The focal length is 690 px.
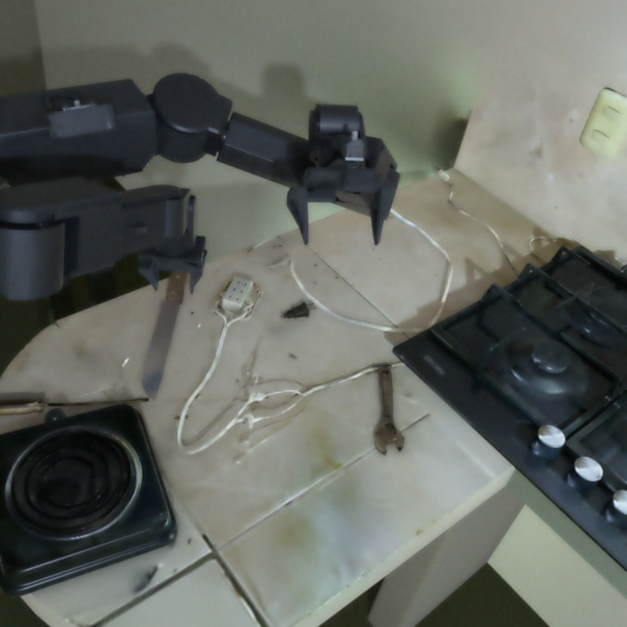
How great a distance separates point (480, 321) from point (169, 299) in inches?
21.40

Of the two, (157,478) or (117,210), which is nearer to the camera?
(117,210)

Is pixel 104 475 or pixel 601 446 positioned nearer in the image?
pixel 104 475

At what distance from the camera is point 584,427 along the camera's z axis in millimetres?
1048

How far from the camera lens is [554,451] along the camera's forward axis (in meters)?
0.981

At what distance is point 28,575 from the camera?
2.660 feet

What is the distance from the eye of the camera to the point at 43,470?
88.5cm

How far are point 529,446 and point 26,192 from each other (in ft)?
2.507

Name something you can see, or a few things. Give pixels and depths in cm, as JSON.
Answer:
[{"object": "black electric coil hot plate", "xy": [77, 517], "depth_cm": 84.6}, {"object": "burner cap", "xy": [552, 356], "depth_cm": 110.6}, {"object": "white cord", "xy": [246, 419], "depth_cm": 99.8}, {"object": "knife", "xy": [155, 361], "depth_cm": 110.6}]

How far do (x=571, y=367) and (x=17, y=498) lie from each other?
0.848m

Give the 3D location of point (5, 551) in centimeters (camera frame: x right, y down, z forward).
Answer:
(-36.7, 28.3, 81.7)

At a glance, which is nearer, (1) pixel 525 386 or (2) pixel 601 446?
(2) pixel 601 446

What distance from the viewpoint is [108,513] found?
856mm

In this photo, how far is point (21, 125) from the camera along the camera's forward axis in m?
1.036

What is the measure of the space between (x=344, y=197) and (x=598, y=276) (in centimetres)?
52.4

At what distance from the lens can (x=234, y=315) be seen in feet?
3.947

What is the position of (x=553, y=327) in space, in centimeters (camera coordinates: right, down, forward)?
(42.1, 2.5, 120.6)

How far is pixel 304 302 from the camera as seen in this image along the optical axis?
1.223 meters
